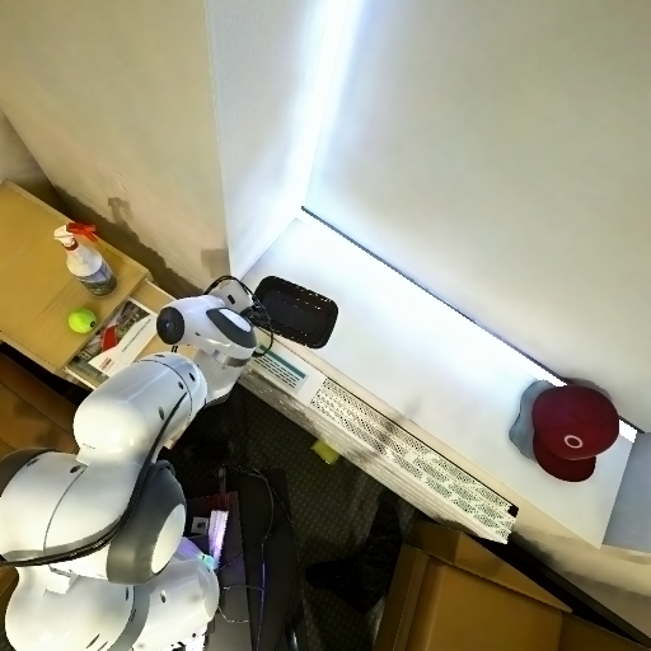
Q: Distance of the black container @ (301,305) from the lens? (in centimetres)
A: Estimated at 113.3 cm.
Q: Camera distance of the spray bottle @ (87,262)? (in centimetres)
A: The camera is 108.1 cm from the spray bottle @ (87,262).
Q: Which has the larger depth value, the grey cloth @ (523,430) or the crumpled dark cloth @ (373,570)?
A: It's the crumpled dark cloth.
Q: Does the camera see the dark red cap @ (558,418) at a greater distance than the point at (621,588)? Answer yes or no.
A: No
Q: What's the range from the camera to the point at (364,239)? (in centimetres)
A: The point at (364,239) sits about 129.5 cm away.
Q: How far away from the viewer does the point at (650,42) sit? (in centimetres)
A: Roughly 57.8 cm from the viewpoint.
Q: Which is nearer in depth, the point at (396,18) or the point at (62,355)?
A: The point at (396,18) is closer to the camera.
